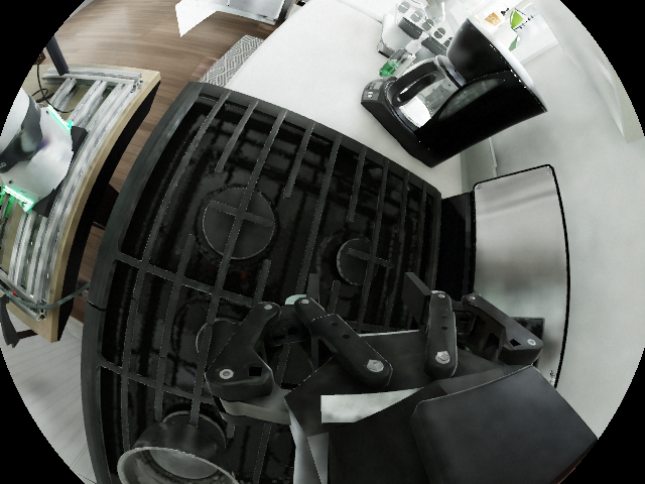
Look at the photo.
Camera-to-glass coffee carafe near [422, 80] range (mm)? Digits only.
334
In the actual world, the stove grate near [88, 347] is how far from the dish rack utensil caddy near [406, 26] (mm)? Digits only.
919
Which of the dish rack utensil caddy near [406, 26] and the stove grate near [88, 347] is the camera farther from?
dish rack utensil caddy
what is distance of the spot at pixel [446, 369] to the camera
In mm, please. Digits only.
62
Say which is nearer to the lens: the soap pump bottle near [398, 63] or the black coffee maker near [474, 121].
black coffee maker
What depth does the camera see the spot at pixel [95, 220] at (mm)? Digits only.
339
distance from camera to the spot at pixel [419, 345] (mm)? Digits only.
84
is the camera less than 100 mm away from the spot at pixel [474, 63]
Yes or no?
no
